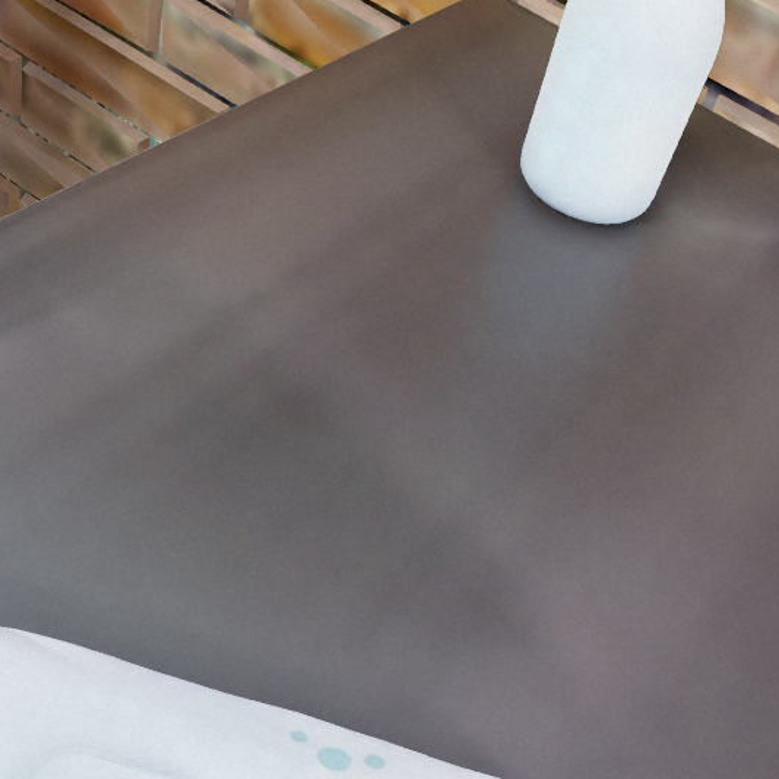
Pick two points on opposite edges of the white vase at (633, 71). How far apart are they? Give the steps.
Physical span ≈ 6.2 cm
Endpoints: (554, 47), (699, 92)
Span in pixels = √((699 − 554)² + (92 − 47)²) = 152 px
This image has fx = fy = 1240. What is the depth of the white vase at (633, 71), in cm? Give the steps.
Depth = focal length × physical span / span in pixels = 1240 × 6.2 / 152 = 50.6 cm
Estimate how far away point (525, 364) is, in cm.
45.6
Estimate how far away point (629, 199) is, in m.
0.526
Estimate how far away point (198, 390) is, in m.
0.400
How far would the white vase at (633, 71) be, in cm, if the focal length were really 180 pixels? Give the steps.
Depth = focal length × physical span / span in pixels = 180 × 6.2 / 152 = 7.3 cm
